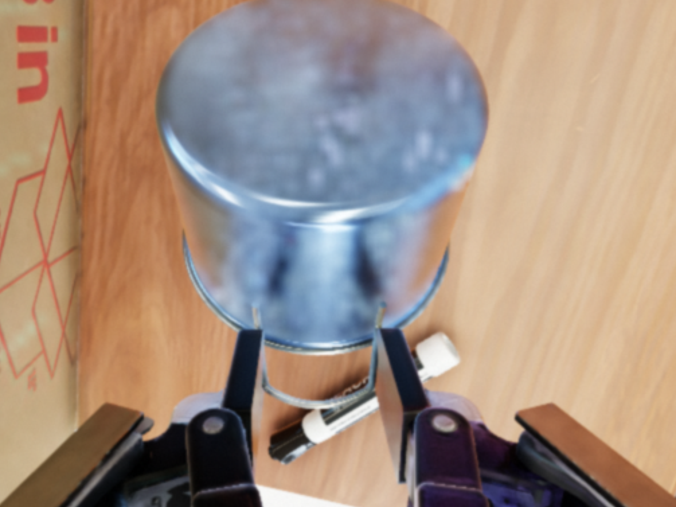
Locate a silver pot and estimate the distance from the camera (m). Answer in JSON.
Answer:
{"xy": [339, 85], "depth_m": 0.145}

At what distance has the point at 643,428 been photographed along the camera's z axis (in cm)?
32.0

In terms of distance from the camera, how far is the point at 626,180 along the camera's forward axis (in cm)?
27.2

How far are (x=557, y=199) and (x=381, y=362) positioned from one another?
0.517 ft

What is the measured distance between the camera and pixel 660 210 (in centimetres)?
27.6

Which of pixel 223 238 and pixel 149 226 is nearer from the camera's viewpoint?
pixel 223 238

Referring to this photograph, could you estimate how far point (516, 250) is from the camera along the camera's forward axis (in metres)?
0.29

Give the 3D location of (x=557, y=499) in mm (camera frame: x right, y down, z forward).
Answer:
(43, 49, 121)

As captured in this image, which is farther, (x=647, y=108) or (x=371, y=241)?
(x=647, y=108)

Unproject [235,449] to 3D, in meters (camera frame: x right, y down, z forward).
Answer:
(-0.020, 0.039, 0.114)

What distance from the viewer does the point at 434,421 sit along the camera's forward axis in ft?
0.41

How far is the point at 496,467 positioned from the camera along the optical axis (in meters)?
0.12

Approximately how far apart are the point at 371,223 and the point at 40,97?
0.20 meters

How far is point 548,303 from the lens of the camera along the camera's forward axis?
0.30m

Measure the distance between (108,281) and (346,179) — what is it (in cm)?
22.6

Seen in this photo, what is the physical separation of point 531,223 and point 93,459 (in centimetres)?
23.2

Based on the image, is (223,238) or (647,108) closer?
(223,238)

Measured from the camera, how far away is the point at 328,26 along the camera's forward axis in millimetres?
159
